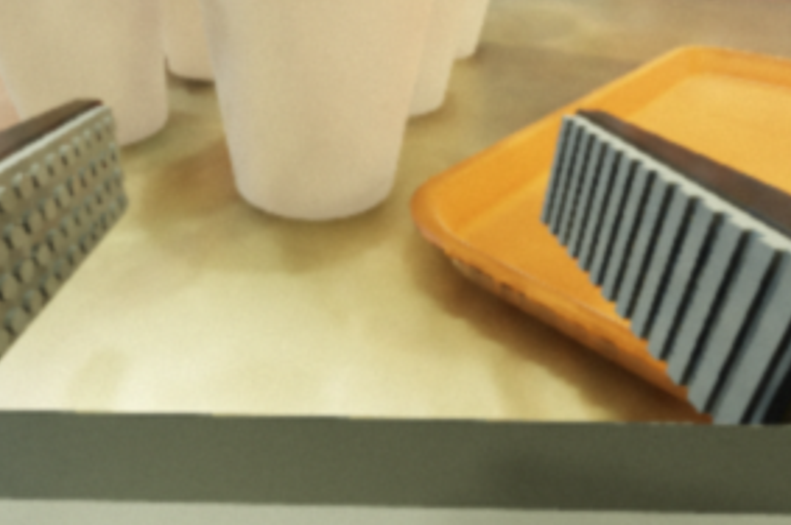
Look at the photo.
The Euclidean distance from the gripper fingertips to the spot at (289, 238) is 0.06 metres.
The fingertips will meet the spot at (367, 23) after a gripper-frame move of 0.01 metres right, 0.02 metres up and 0.03 metres forward.
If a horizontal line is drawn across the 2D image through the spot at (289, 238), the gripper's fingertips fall above it.
